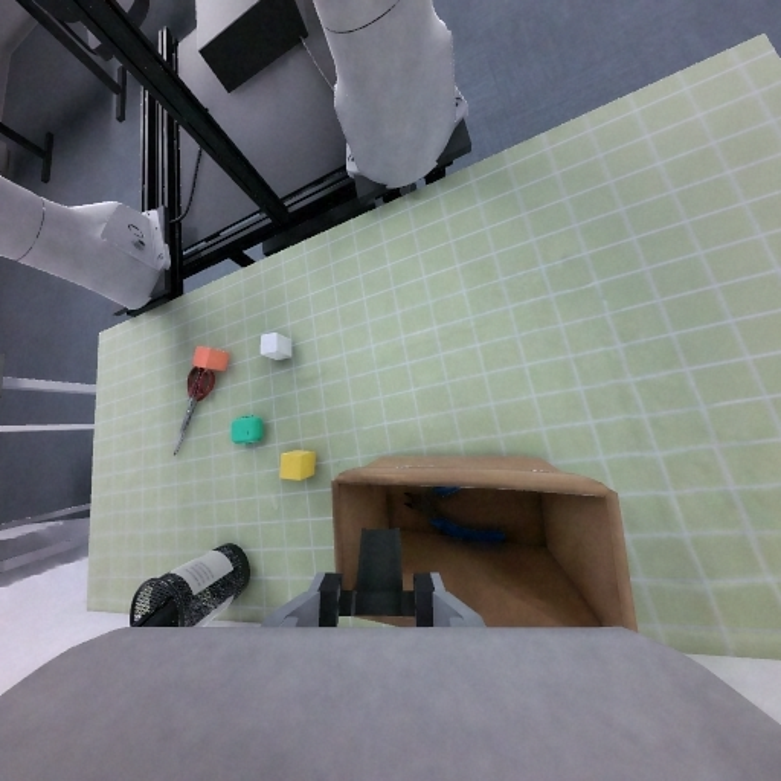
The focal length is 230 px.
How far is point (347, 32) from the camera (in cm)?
21.8
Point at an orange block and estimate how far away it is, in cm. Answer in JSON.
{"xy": [209, 360], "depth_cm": 39.5}
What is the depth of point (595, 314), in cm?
26.5
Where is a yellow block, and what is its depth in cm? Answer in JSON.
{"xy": [304, 467], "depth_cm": 32.3}
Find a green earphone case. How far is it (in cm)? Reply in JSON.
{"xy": [250, 432], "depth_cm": 36.6}
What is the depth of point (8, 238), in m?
0.336
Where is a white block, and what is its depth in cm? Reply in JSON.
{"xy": [281, 343], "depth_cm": 36.5}
